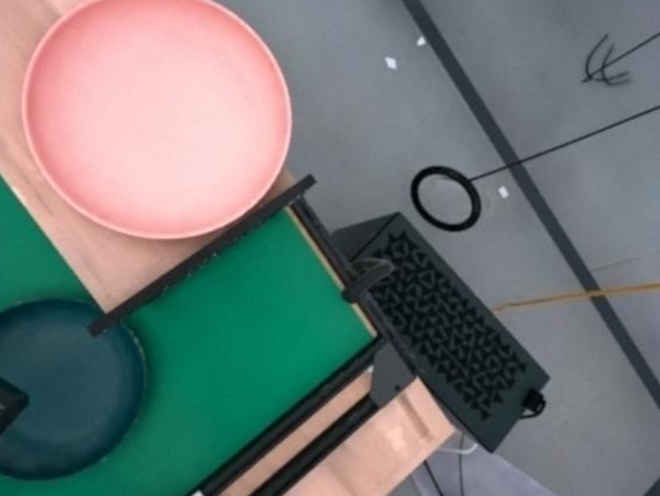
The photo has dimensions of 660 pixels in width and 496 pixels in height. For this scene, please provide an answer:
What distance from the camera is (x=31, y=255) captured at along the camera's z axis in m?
0.358

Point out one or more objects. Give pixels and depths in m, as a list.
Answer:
- salmon pink plate (168, 157): 0.269 m

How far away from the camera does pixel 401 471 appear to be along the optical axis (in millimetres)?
503

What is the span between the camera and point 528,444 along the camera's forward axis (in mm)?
1508

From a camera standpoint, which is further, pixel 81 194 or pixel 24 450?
pixel 24 450

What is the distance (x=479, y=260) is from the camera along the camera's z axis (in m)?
1.457

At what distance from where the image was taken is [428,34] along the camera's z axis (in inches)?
55.47

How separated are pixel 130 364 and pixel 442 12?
1.672m

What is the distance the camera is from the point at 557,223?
157.7cm

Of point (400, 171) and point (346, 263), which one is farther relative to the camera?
point (400, 171)

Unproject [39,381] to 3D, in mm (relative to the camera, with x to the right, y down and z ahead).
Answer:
(-335, 152, 355)

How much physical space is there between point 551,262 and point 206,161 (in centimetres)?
164.4

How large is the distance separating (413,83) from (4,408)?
1.502 metres

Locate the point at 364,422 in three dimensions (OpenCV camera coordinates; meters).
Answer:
(0.040, 0.228, 0.465)

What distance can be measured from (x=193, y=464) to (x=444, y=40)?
163.3 cm

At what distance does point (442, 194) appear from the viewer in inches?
55.64

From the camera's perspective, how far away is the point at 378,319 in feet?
1.572

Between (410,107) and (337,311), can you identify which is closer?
(337,311)
